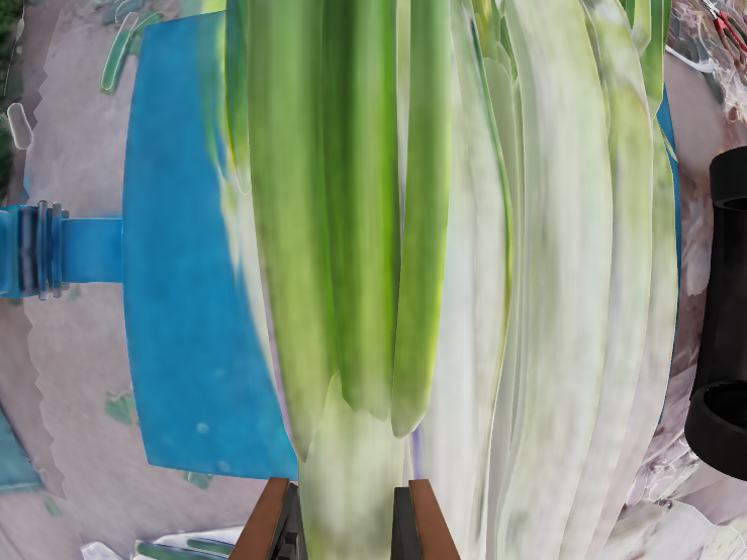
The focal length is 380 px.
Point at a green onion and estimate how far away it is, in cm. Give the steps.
Position in the image: (330, 300)
Opposite edges: (259, 258), (444, 258)
Size in the image = 444 - 259 = 185 px
Real size ≈ 3.1 cm
Depth = focal length * real size / size in the image = 380 * 3.1 / 185 = 6.4 cm
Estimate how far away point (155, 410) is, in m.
0.220
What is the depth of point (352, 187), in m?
0.063
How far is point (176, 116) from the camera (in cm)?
21.3
